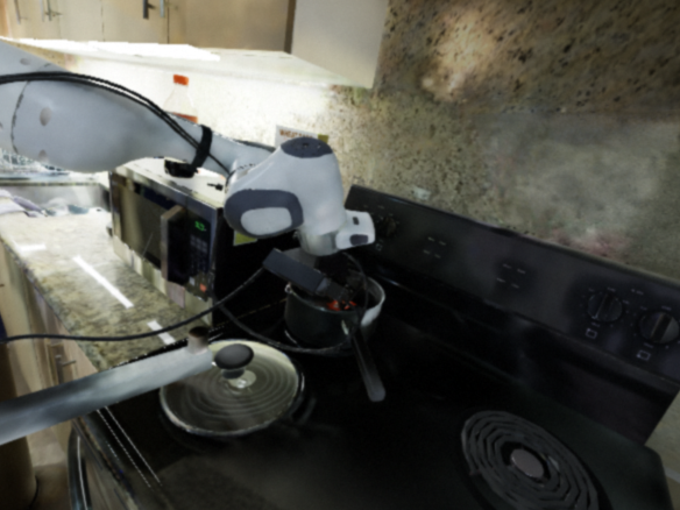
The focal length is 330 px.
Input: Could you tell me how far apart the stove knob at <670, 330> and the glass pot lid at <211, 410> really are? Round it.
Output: 27 in or so.
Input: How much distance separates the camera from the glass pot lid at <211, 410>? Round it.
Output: It's roughly 18 in from the lens.
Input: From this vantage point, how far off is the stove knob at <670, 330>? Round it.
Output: It's 19 in away.
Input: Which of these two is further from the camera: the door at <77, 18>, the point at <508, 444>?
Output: It would be the door at <77, 18>.
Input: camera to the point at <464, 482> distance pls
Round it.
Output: 17 in or so.
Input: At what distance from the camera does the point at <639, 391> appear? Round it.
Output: Looks like 21 in.
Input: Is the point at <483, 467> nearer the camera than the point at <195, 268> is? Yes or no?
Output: Yes
